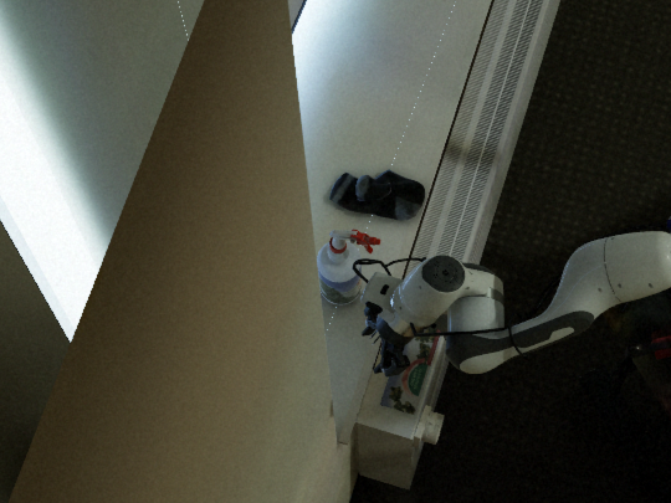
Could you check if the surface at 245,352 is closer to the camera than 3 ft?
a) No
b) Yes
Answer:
a
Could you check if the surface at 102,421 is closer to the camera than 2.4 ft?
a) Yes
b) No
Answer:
b
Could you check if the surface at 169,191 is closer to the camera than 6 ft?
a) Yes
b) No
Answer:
a
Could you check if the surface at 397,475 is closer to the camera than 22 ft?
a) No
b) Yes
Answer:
b
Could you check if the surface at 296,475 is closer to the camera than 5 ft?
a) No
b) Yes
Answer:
a
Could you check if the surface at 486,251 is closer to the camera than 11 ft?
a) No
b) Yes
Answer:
a
